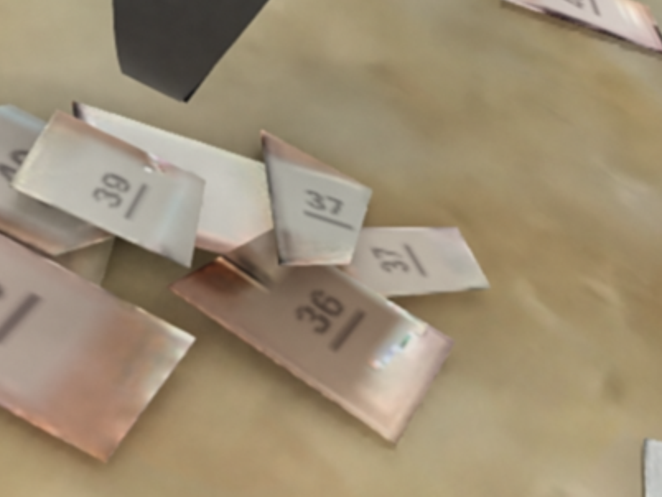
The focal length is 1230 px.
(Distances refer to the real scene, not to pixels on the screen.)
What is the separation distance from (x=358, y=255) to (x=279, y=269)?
0.024 metres

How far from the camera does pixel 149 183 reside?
0.244 m

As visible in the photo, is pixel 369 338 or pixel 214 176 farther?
pixel 214 176

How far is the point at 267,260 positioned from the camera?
242 mm

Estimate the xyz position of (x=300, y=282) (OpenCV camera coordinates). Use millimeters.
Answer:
(-6, 7, 242)

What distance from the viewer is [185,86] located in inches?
7.68

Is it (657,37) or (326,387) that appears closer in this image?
(326,387)

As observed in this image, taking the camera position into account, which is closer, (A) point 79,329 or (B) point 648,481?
(A) point 79,329

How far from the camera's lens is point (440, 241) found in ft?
0.898

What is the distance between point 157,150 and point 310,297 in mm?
47

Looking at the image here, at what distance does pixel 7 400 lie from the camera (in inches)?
7.77

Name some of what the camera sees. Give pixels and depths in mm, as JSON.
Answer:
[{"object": "pale tag", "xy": [83, 180], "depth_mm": 236}]

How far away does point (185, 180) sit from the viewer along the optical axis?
0.819 ft

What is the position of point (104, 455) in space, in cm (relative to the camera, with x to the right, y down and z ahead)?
(-3.6, 3.3, 19.6)

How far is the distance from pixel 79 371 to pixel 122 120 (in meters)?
0.072

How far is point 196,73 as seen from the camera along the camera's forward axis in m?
0.189

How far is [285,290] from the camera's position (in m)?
0.238

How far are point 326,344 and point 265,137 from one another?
6.5cm
